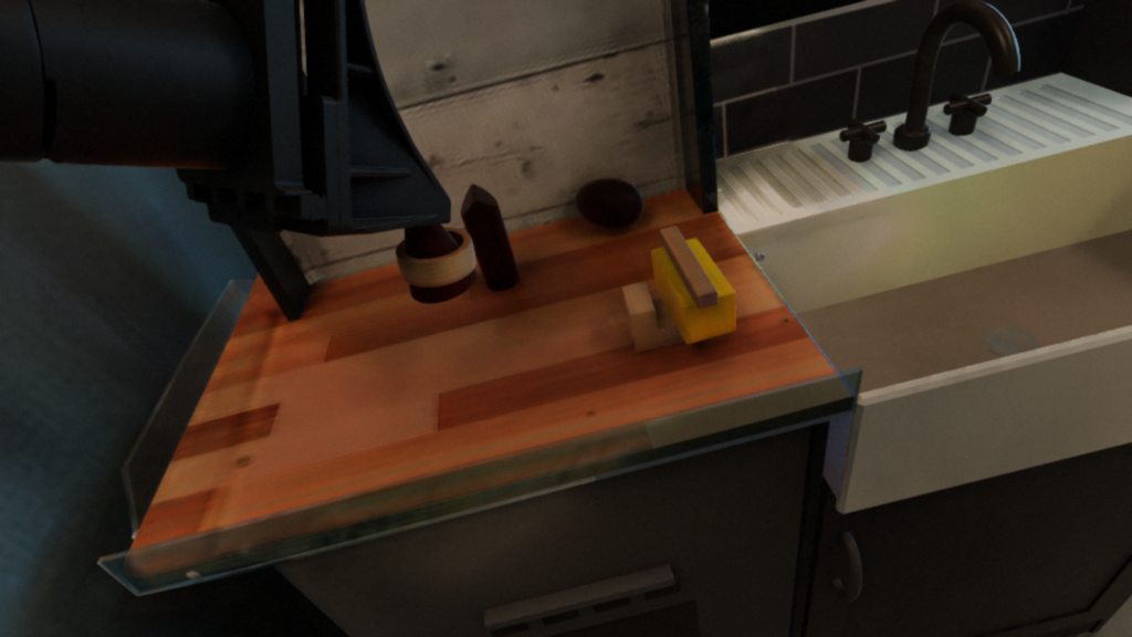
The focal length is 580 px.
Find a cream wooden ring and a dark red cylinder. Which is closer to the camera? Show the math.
Cream wooden ring: pixel (417, 272), depth ≈ 29.9 cm
Dark red cylinder: pixel (496, 268), depth ≈ 41.6 cm
Depths: 29.9 < 41.6
Answer: cream wooden ring
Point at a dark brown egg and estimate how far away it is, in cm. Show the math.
Pixel: (600, 200)
Edge pixels: (574, 203), (643, 203)
Size in the image = 643 - 574 = 69 px
True size ≈ 5.5 cm
Depth = focal length × true size / size in the image = 580 × 5.5 / 69 = 46.2 cm
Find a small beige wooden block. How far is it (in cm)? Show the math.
Pixel: (645, 332)
Edge pixels: (643, 282), (659, 347)
Size in the image = √((659 - 643)² + (347 - 282)²) = 67 px
True size ≈ 4.0 cm
Depth = focal length × true size / size in the image = 580 × 4.0 / 67 = 34.6 cm
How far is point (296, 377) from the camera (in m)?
0.401
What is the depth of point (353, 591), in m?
0.370
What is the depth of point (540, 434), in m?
0.320
